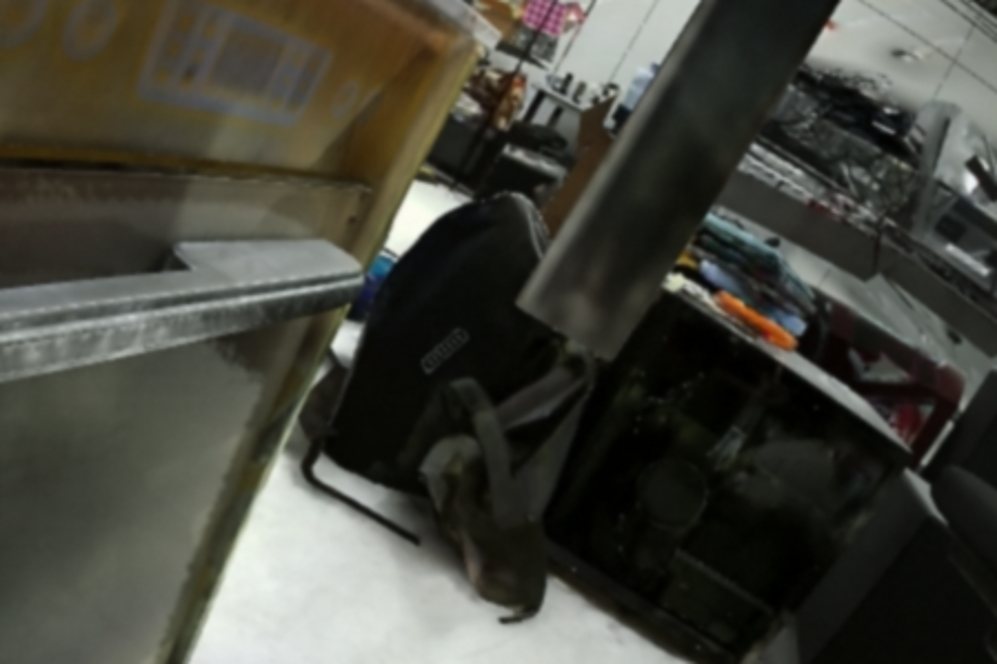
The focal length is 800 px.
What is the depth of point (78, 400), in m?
0.27
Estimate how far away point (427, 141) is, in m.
0.38
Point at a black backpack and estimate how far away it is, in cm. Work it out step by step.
Pixel: (494, 463)
Endpoints: (470, 580), (530, 330)
Size in pixels = √((530 - 470)² + (580 - 330)²) = 257 px
True size ≈ 32.6 cm
Depth = focal length × true size / size in pixels = 800 × 32.6 / 257 = 101.5 cm
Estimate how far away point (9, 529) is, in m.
0.27
